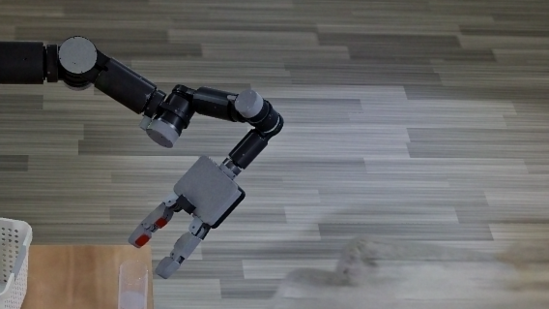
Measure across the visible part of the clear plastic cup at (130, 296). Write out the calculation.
True span ≈ 6.9 cm
Opposite edges: (118, 296), (147, 297)
Span in pixels = sqrt((147 - 118)^2 + (297 - 296)^2) = 29 px
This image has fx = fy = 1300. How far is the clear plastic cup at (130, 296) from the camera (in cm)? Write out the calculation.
Distance = focal length * true span / span in pixels = 1300 * 6.9 / 29 = 309.3 cm
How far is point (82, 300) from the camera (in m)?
3.153
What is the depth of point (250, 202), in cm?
461.4
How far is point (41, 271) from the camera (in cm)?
321.6
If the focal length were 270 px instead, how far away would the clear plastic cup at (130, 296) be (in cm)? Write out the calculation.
Distance = focal length * true span / span in pixels = 270 * 6.9 / 29 = 64.2 cm
